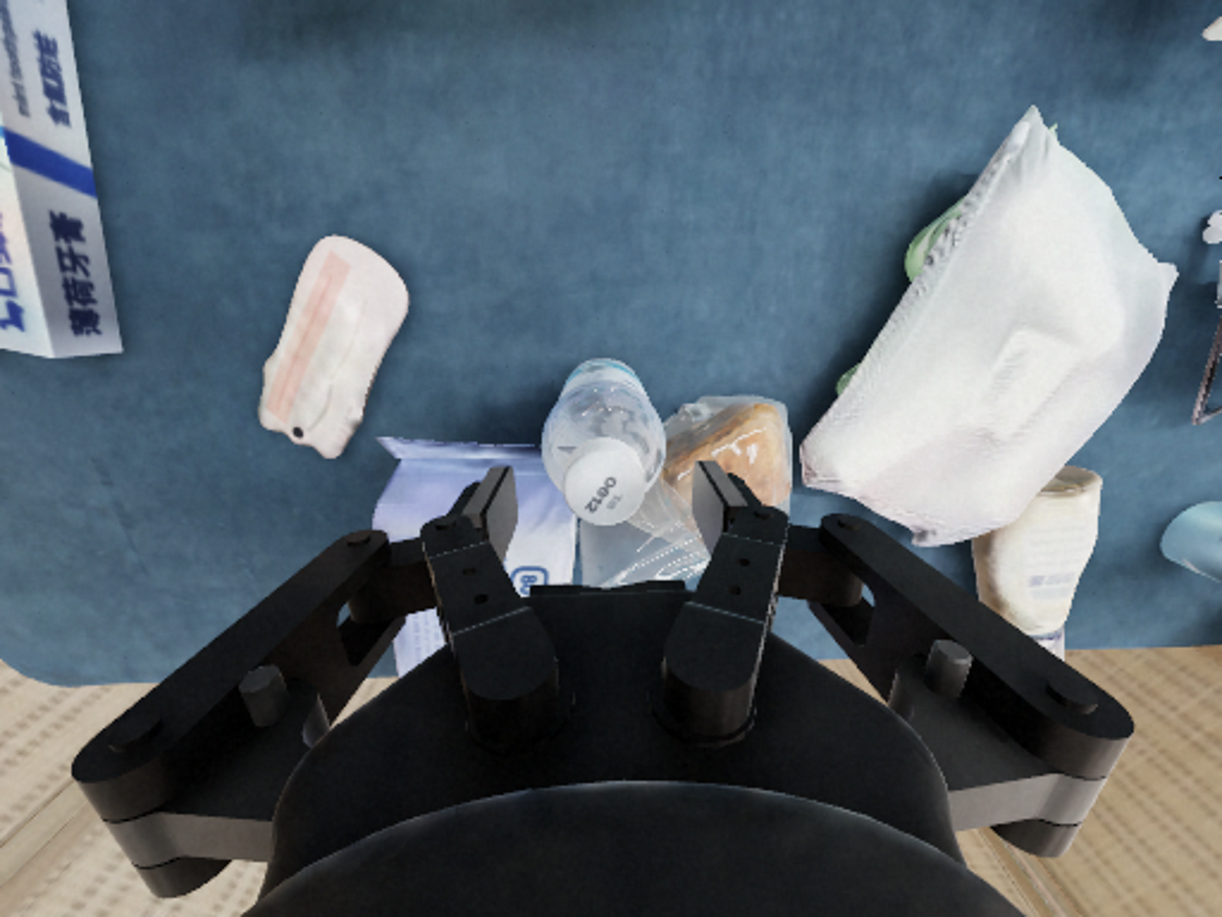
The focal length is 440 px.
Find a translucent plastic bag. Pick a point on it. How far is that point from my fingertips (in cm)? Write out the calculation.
Where the fingertips would meet: pixel (604, 490), depth ≈ 15.4 cm
Translucent plastic bag: pixel (1051, 254), depth ≈ 23.4 cm
Ahead = object depth - fingertip depth = 23.4 - 15.4 = 8.0 cm
Right of the fingertips ≈ 23.6 cm
Down from the fingertips ≈ -11.9 cm
Distance = √(ahead² + right² + down²) = √(8.0² + 23.6² + (-11.9)²) = 27.6 cm
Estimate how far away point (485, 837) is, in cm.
2.5
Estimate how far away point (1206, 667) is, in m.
0.733
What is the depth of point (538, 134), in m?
0.260
